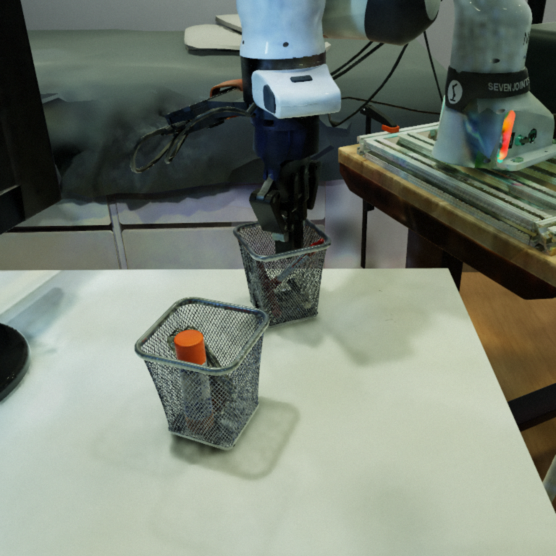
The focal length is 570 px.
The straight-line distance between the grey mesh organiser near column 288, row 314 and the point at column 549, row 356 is 1410mm.
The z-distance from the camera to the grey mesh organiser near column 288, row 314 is 708mm.
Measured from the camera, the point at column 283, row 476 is 511mm away.
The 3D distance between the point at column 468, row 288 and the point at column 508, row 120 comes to 1410mm.
